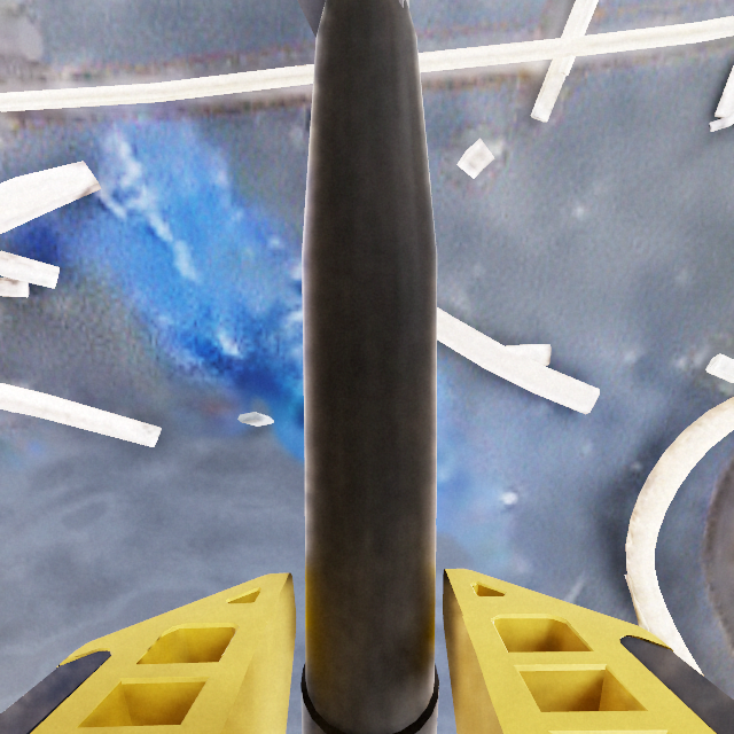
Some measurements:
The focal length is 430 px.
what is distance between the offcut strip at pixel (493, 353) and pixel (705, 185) Approximately 87mm.
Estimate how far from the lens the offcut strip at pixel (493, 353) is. Somewhere near 144mm.
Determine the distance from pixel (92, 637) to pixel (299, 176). 189mm or so.
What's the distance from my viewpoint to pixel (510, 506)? The depth is 161mm.
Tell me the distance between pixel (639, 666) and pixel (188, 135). It comes to 162mm.
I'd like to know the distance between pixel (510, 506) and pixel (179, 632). Roughly 127mm.
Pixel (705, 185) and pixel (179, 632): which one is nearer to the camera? That would be pixel (179, 632).
